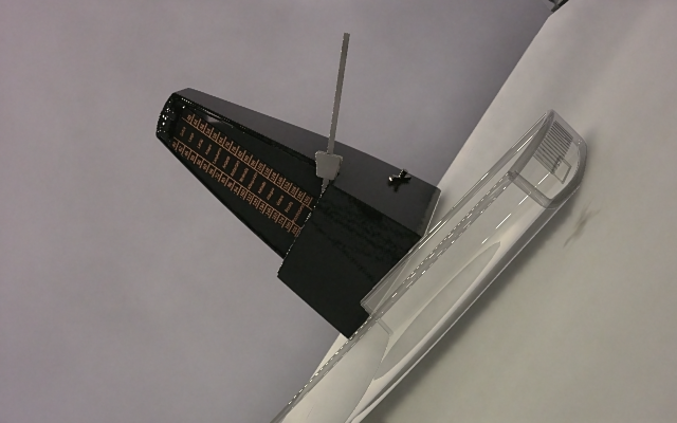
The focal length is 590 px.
The black metronome @ (337, 237) or the clear metronome cover @ (408, 331): which one is nearer the camera?
=> The clear metronome cover.
Tell me the distance from the camera to the spot at pixel (98, 217). Use cm.
=> Roughly 67.5 centimeters.
From the camera, how far is the spot at pixel (203, 139) (cm)?
=> Roughly 40.8 centimeters.
Let me know the depth of the spot at pixel (2, 203). Use cm.
=> Roughly 69.3 centimeters.
how far away is the spot at pixel (566, 405) from the camera in this shot
Use cm.
=> Roughly 7.8 centimeters.
